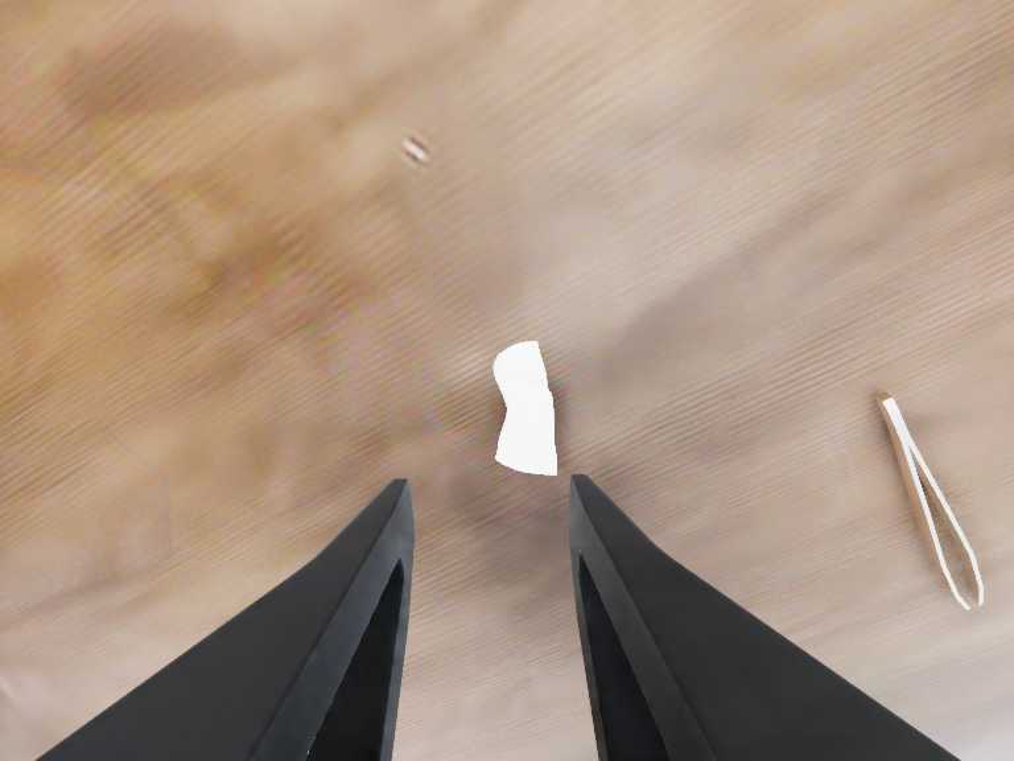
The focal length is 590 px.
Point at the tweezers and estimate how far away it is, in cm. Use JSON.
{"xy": [905, 440], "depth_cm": 12.8}
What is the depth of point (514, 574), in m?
0.155
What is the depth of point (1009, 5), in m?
0.093
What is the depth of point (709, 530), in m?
0.149
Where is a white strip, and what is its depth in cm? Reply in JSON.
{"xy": [530, 422], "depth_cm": 12.1}
